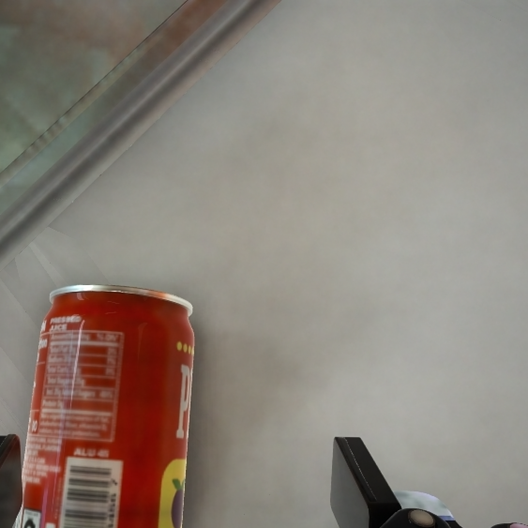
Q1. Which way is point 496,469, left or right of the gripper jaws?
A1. Right

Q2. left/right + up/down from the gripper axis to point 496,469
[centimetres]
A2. Right: 12.5 centimeters, then down: 3.9 centimeters

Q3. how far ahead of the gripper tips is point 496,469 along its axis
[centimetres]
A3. 6.0 centimeters

